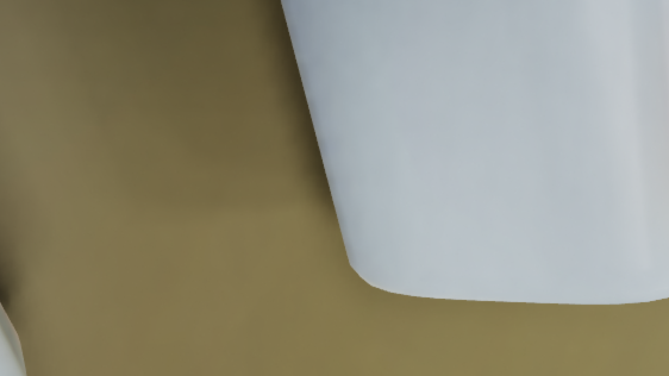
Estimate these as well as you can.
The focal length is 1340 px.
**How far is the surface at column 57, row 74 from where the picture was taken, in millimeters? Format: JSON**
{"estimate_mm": 199}

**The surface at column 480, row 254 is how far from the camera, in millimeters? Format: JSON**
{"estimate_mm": 191}

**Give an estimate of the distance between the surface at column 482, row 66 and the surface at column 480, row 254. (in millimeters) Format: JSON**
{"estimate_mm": 32}

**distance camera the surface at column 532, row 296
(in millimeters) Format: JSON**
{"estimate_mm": 194}

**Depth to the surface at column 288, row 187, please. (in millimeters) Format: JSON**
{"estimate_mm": 220}

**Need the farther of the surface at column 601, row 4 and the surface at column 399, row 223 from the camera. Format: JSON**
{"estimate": "surface at column 399, row 223"}

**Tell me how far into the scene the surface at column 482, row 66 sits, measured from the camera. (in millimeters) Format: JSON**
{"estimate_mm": 173}

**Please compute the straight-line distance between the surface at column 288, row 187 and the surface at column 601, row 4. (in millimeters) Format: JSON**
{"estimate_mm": 74}

